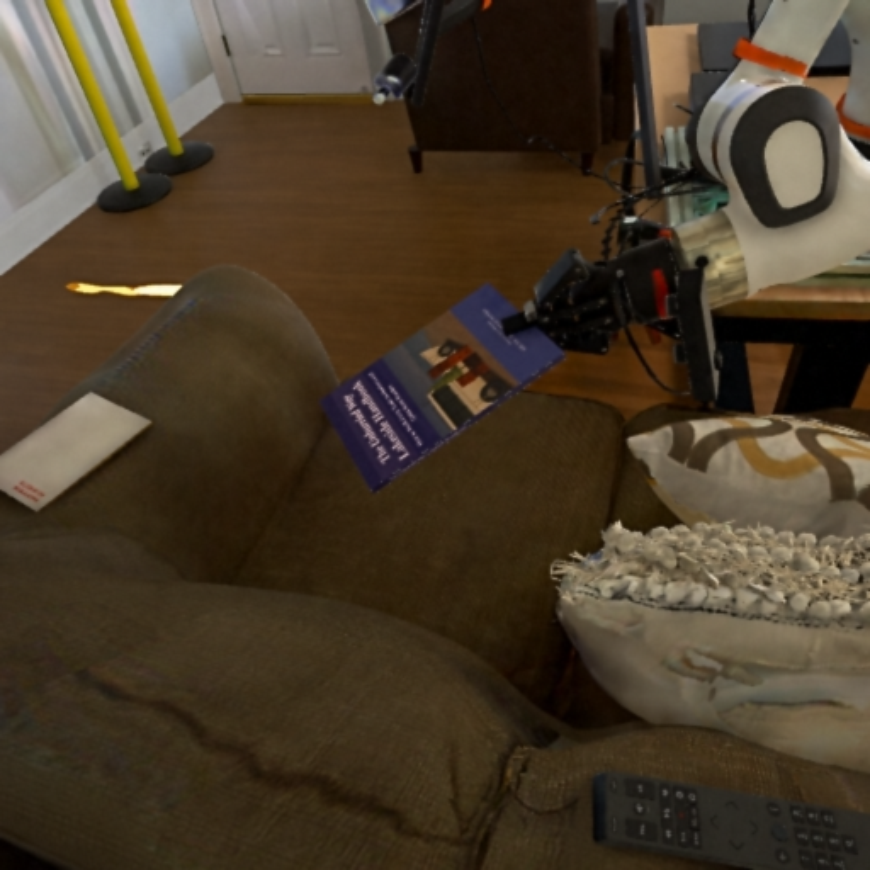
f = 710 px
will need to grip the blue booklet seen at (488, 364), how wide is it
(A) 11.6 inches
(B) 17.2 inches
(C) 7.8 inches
(C)
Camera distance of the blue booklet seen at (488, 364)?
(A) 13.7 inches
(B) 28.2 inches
(B)
